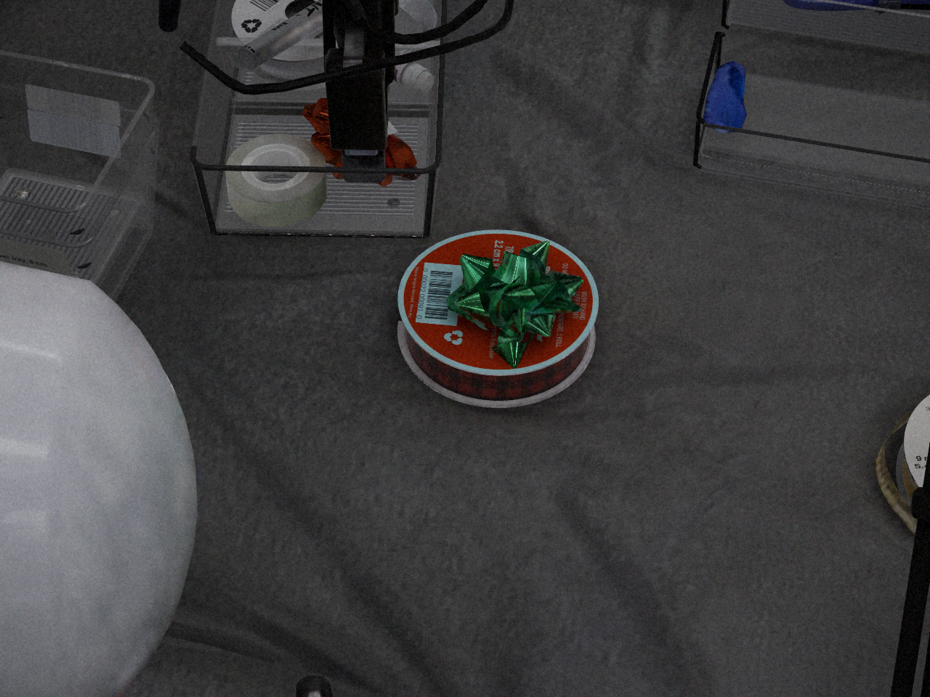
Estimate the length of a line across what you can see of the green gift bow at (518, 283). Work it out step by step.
Actual size ≈ 4.8 cm
Opposite edges: (475, 323), (547, 259)
Apparent size = √((547 - 475)² + (323 - 259)²) = 96 px
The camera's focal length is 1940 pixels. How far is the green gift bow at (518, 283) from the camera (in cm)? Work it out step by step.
Depth = focal length × actual size / apparent size = 1940 × 4.8 / 96 = 97.0 cm
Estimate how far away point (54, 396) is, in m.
0.360
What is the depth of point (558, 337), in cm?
94.8
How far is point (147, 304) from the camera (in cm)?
99.5
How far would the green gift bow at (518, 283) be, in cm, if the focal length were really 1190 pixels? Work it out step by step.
Depth = focal length × actual size / apparent size = 1190 × 4.8 / 96 = 59.5 cm
